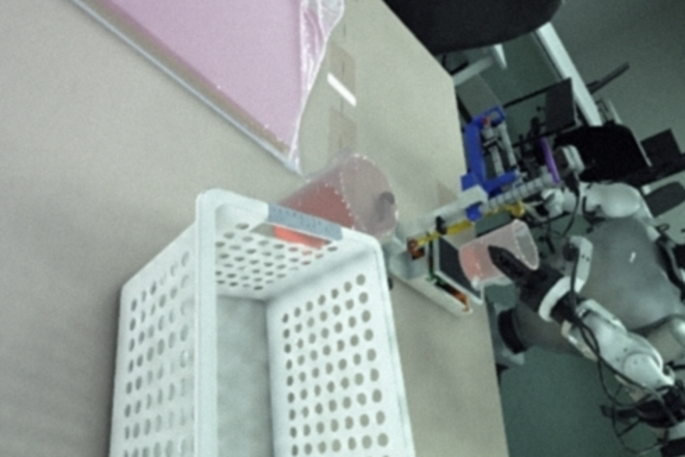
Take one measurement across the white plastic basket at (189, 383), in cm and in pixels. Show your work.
True size ~ 21.0 cm
Opposite edges: (116, 368), (401, 368)
Size in pixels = 401 - 116 = 285 px
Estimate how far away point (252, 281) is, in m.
0.439
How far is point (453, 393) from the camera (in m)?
0.709
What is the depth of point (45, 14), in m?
0.418
